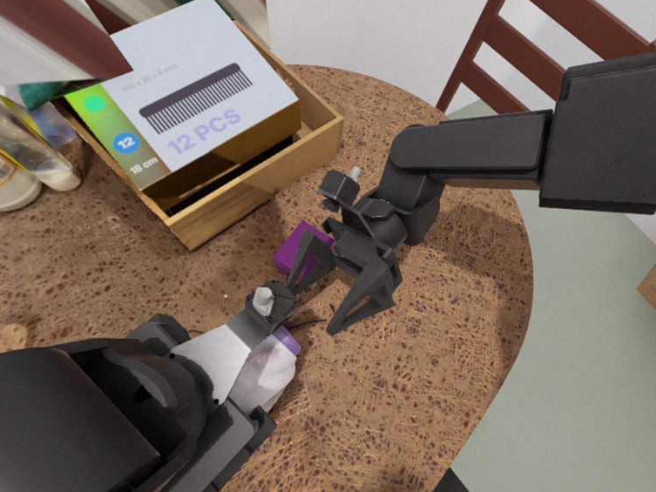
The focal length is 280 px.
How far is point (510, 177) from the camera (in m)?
0.25
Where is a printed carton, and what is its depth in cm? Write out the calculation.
Position in the image: (197, 52)
Edge pixels: (112, 156), (252, 44)
Size in the image = √((252 - 112)² + (156 - 44)²) = 179 px
True size ≈ 25.4 cm
Distance = focal length × true size / size in the image = 280 × 25.4 / 179 = 39.7 cm
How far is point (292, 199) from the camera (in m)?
0.51
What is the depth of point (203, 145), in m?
0.38
